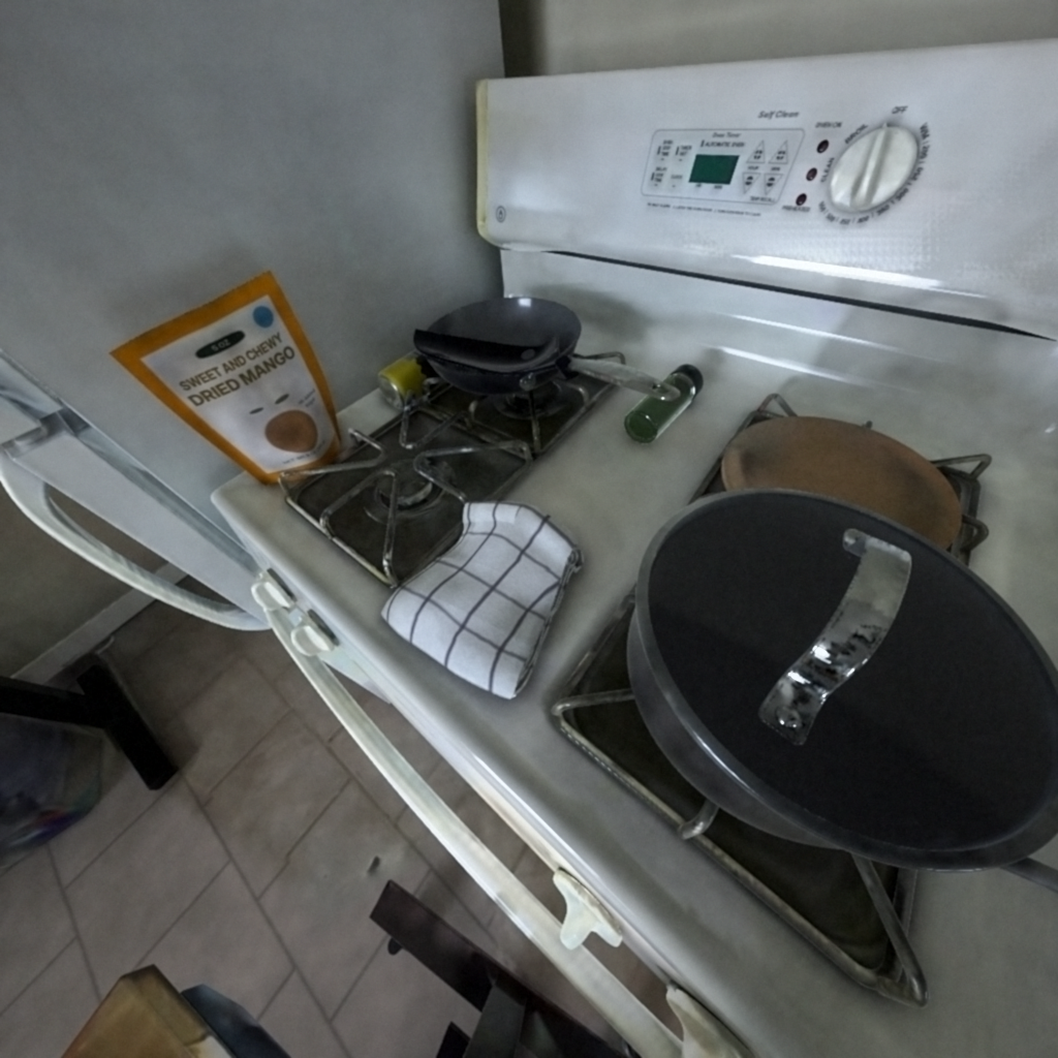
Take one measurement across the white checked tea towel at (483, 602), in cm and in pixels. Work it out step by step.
Physical size ~ 14.8 cm
Edge pixels: (441, 664), (546, 512)
Size in the image = sqrt((546 - 441)**2 + (664 - 512)**2) = 185 px
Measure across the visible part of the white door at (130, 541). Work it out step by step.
Physical size ~ 13.1 cm
Edge pixels: (106, 572), (172, 491)
Size in the image = sqrt((172 - 106)**2 + (572 - 491)**2) = 104 px
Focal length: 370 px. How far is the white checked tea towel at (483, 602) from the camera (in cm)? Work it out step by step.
Distance = focal length * physical size / size in the image = 370 * 14.8 / 185 = 29.6 cm
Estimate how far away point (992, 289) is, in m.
0.312
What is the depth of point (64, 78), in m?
0.279
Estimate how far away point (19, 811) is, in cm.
90.3
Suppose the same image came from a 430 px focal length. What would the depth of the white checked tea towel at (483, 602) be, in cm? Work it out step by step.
Distance = focal length * physical size / size in the image = 430 * 14.8 / 185 = 34.4 cm
